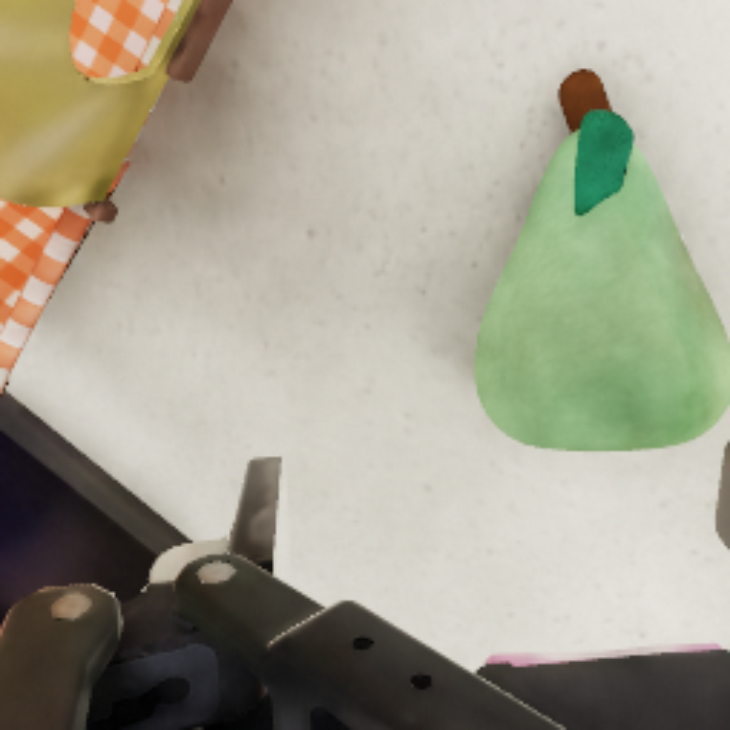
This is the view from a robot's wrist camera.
Any idea how far the surface at [308, 320] is from the green pear plush toy located at [642, 357]?
(A) 47 mm
(B) 223 mm
(C) 103 mm
(D) 484 mm
-> C
Hey, which is nearer the camera, the surface at [573, 349] or the surface at [372, 208]?
(A) the surface at [372, 208]
(B) the surface at [573, 349]
-> B
Report the depth value at the surface at [308, 320].
(A) 46 mm
(B) 142 mm
(C) 80 mm
(D) 249 mm
-> D
Compute the depth of the green pear plush toy located at [642, 357] in camera coordinates.
(A) 326 mm
(B) 185 mm
-> B
Which of the surface at [561, 133] and the surface at [102, 642] is at the greater distance from the camera?
(A) the surface at [561, 133]
(B) the surface at [102, 642]
-> A
